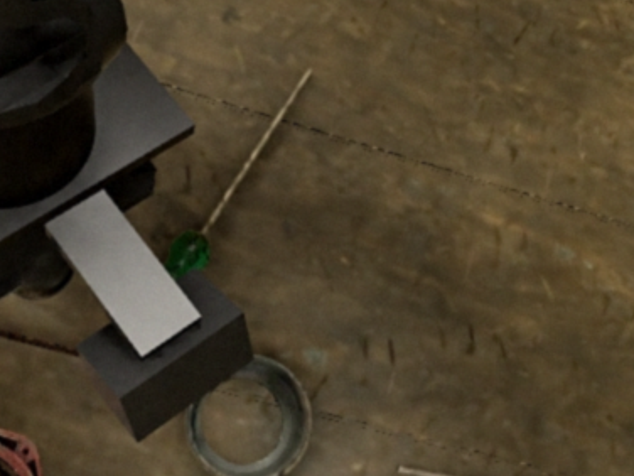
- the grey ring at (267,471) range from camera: 45.4 cm
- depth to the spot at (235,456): 45.6 cm
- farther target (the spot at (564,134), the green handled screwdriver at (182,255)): The spot at (564,134)
